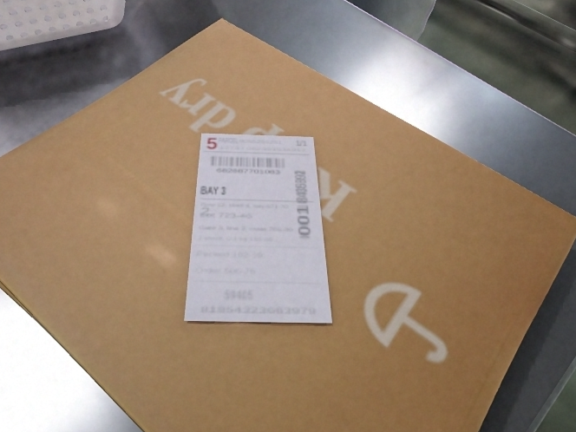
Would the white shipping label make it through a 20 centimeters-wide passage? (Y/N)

Y

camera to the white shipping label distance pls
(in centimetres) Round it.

Close to 23 centimeters.

